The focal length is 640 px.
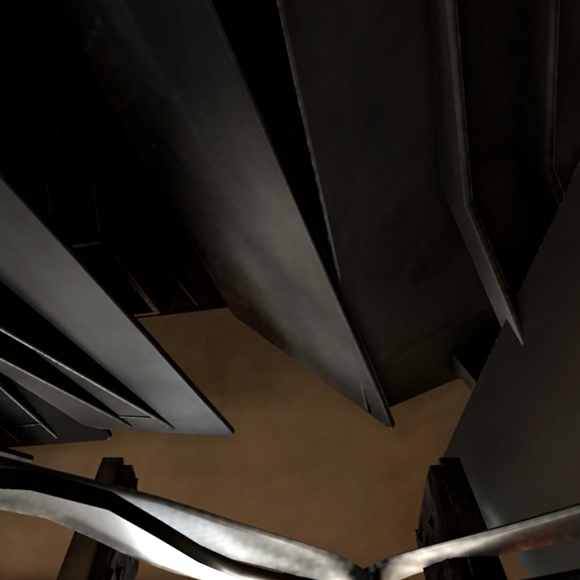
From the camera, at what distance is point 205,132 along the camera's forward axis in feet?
0.665

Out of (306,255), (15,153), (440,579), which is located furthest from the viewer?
(15,153)

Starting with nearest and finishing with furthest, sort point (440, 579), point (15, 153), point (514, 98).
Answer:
point (440, 579), point (514, 98), point (15, 153)

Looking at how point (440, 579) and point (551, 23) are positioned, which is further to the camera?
point (551, 23)

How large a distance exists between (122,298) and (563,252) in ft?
0.797

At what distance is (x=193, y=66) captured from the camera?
175 millimetres

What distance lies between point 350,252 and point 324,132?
0.052 metres

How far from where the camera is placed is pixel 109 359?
25.9cm

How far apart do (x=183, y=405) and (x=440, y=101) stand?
0.587 feet

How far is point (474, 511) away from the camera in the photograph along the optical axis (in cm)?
11.7

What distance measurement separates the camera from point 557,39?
6.36 inches

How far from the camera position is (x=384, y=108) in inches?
6.91

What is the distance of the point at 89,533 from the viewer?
0.155 feet

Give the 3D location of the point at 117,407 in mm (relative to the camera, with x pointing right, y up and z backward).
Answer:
(-83, -57, -308)

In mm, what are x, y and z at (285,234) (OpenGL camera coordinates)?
(-1, 19, -217)

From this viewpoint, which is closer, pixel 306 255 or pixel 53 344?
pixel 306 255

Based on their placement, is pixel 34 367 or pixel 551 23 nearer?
pixel 551 23

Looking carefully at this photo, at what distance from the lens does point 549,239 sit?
17.9cm

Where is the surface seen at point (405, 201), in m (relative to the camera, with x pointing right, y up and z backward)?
(0.037, 0.028, -0.206)

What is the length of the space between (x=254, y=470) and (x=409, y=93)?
22.3cm

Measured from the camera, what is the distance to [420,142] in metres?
0.189

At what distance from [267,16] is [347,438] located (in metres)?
0.203

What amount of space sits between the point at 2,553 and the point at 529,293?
1.029 ft
